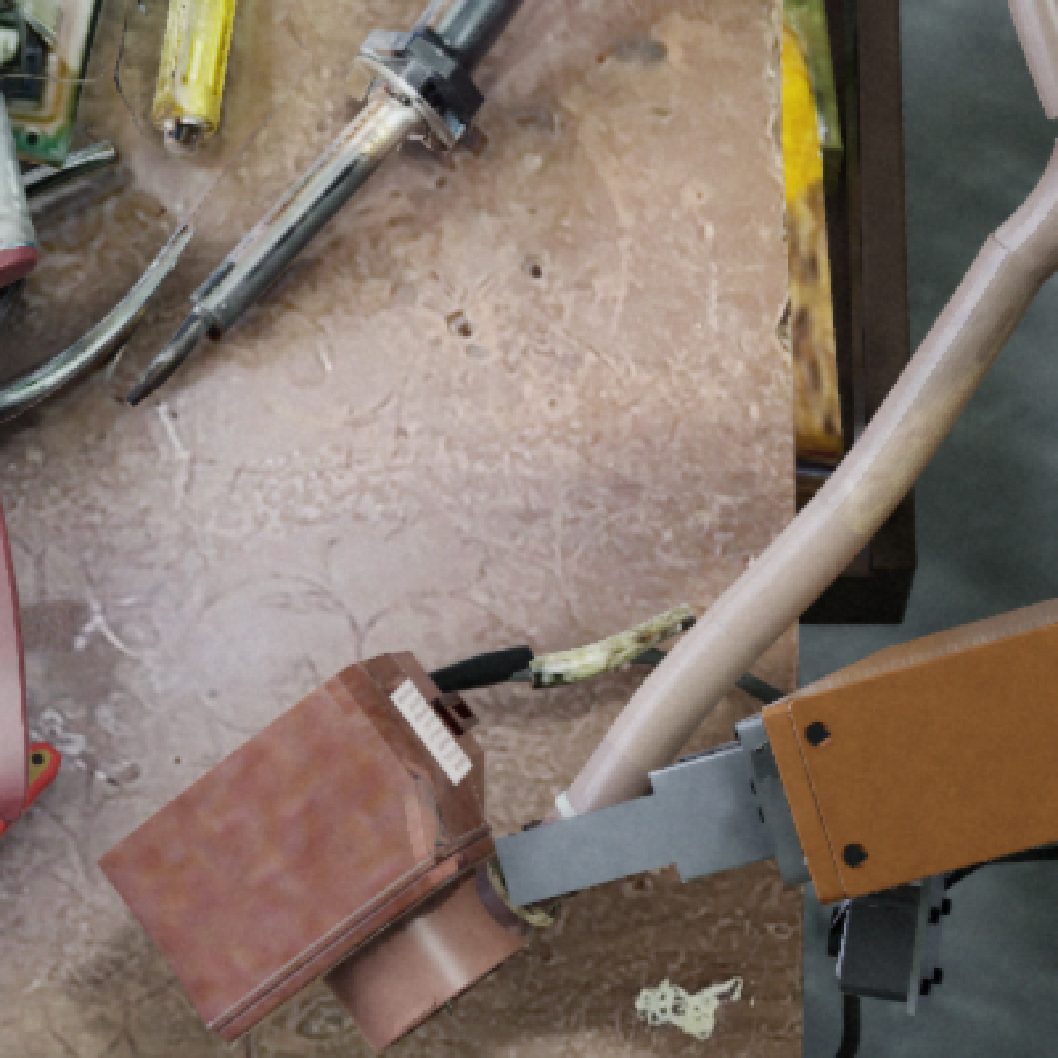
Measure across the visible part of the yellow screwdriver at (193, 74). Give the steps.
Actual size ≈ 1.7 cm
Opposite edges: (158, 69), (224, 79)
Size in pixels = √((224 - 158)² + (79 - 69)²) = 67 px
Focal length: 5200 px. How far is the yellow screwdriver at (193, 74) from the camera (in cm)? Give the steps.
Distance = focal length · actual size / size in pixels = 5200 · 1.7 / 67 = 131.9 cm
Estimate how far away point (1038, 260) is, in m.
1.135
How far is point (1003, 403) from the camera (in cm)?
218.8
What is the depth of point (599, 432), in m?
1.324
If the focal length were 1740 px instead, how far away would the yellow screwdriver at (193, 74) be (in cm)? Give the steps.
Distance = focal length · actual size / size in pixels = 1740 · 1.7 / 67 = 44.1 cm
